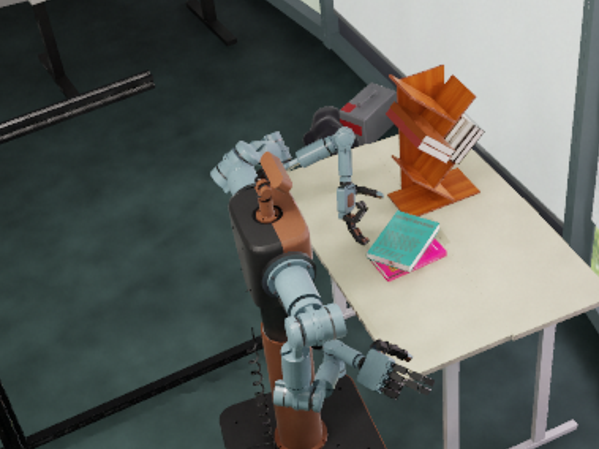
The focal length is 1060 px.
sensor-to-pink book at (x=437, y=253) distance (meters): 3.68
foreground pick, the spot at pixel (x=348, y=117) vs the shelved brown book at (x=416, y=120): shelved brown book at (x=416, y=120)
which farther the shelved red book at (x=432, y=152) or the spot at pixel (x=468, y=375): spot at pixel (x=468, y=375)
viewer distance to the teal book at (x=413, y=234) (meters): 3.72
lens-to-spot at pixel (x=410, y=324) distance (meters): 3.48
depth of the spot at pixel (x=376, y=86) (meters): 5.57
real distance the teal book at (x=413, y=234) to the shelved red book at (x=432, y=152) (meters): 0.32
